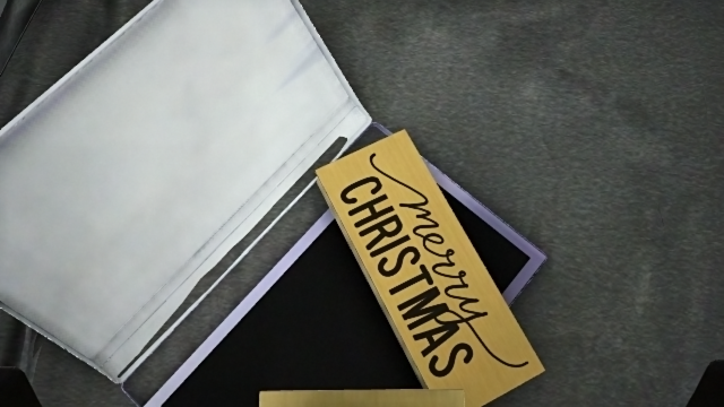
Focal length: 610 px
> in the picture how much farther away the spot at pixel <618, 39> is than the gold rectangular block @ <393, 225>
A. 14 cm
B. 7 cm
B
> in the picture how much farther away the spot at pixel <689, 155> is than the spot at pixel <49, 247>
A. 16 cm
B. 23 cm
C. 11 cm
D. 8 cm
D
> in the picture how much farther away the spot at pixel <309, 6> is than the spot at pixel <252, 375>
A. 15 cm
B. 7 cm
B
